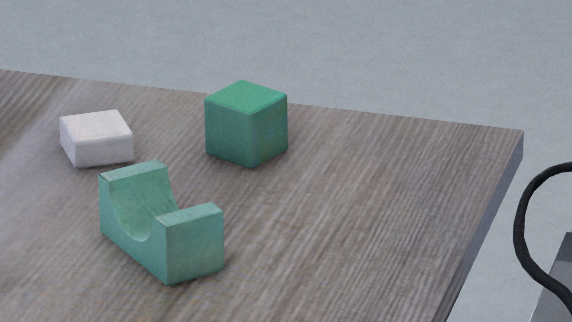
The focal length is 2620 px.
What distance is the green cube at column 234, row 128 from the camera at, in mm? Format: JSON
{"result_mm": 1239}
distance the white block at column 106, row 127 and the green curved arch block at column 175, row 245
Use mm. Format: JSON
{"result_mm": 136}
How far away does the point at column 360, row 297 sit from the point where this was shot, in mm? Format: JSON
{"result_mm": 1129}
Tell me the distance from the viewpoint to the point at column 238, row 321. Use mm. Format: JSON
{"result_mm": 1110}
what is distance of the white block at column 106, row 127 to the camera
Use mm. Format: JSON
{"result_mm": 1250}
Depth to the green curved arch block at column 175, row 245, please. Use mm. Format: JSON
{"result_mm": 1130}
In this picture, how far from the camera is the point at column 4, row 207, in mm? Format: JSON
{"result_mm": 1208}
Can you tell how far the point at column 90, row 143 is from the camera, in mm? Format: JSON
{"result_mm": 1239}
